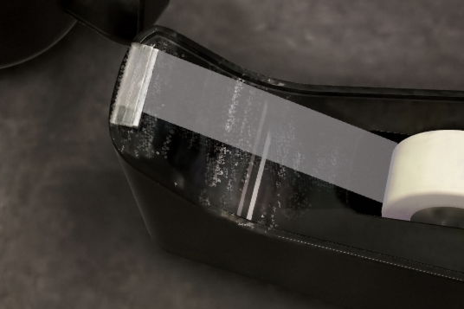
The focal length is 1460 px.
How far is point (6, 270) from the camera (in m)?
0.43
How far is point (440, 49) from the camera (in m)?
0.47
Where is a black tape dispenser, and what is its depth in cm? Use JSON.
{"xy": [291, 191], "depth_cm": 40.5}
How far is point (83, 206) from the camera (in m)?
0.44
